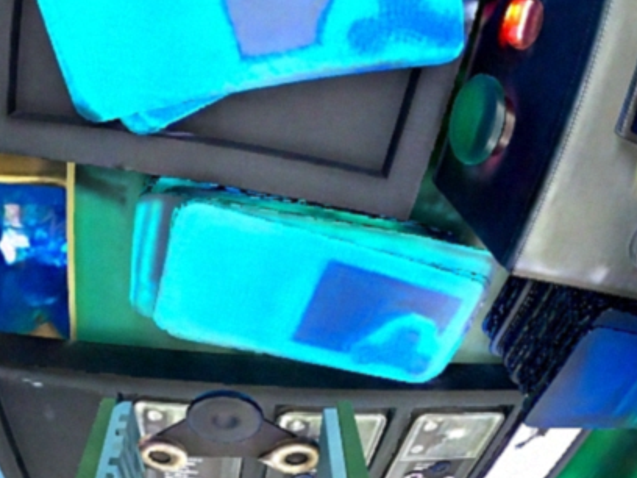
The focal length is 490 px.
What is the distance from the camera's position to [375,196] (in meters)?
0.227

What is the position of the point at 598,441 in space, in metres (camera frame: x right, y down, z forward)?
(0.299, 0.202, 0.425)

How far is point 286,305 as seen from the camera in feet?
0.762

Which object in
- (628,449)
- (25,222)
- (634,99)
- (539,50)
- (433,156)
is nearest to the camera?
(634,99)

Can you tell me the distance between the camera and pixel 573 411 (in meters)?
0.246

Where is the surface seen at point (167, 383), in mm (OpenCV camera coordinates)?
(-87, 85, 268)

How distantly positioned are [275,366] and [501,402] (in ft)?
0.530

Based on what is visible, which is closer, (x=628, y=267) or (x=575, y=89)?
(x=575, y=89)

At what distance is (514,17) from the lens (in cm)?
16.6

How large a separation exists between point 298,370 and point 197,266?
11.4 centimetres

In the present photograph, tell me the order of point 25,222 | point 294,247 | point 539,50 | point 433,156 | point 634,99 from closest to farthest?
point 634,99
point 539,50
point 294,247
point 433,156
point 25,222

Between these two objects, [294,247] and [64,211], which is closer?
[294,247]

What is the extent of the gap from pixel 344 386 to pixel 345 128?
0.513 feet

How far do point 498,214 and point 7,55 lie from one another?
21.2 cm

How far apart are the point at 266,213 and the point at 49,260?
0.745m

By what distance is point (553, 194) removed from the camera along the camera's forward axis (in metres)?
0.151

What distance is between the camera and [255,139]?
215 millimetres

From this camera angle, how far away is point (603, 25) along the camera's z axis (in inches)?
4.94

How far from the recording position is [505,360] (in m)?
0.275

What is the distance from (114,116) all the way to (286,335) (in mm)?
132

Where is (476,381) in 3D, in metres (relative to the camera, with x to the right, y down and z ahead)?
(0.109, 0.095, 0.312)

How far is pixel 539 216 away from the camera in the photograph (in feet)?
0.507

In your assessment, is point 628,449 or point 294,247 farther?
point 628,449
